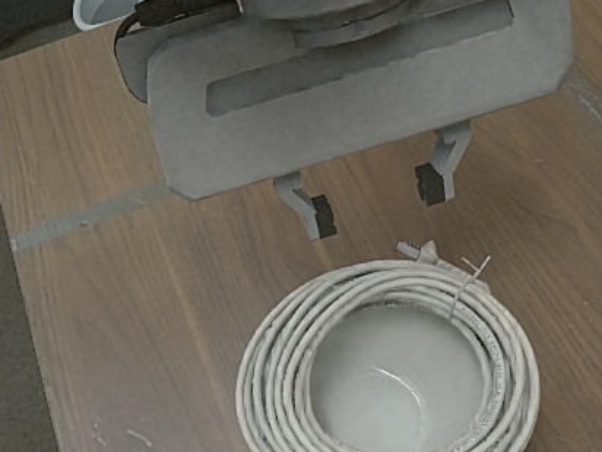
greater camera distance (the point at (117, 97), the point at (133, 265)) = point at (117, 97)
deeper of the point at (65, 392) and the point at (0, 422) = point at (0, 422)
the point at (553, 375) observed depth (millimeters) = 465
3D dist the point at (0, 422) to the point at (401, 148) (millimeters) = 1154
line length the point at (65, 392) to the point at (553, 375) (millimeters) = 326
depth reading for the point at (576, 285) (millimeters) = 500
